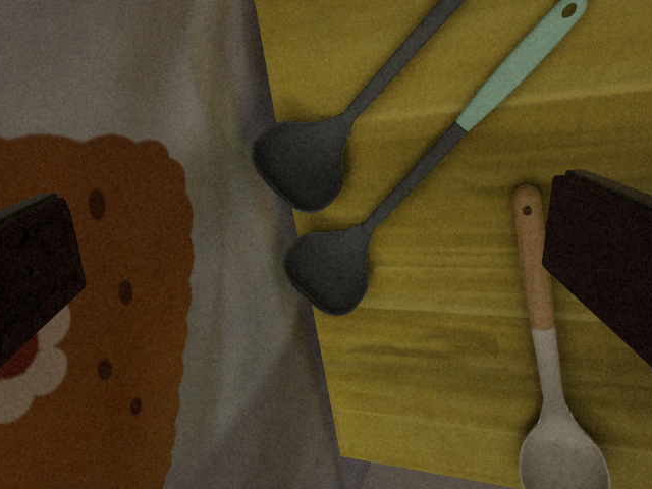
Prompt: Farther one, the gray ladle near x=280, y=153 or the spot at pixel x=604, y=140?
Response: The gray ladle near x=280, y=153.

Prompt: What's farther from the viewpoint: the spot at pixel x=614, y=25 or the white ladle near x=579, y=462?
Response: The white ladle near x=579, y=462.

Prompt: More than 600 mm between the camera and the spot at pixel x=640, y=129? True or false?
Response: False.

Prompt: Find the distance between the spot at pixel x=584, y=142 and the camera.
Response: About 348 mm.

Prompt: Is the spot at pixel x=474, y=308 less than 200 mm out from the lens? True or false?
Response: False.

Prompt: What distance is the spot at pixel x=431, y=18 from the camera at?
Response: About 341 mm.

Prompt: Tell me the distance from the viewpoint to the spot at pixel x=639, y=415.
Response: About 428 mm.

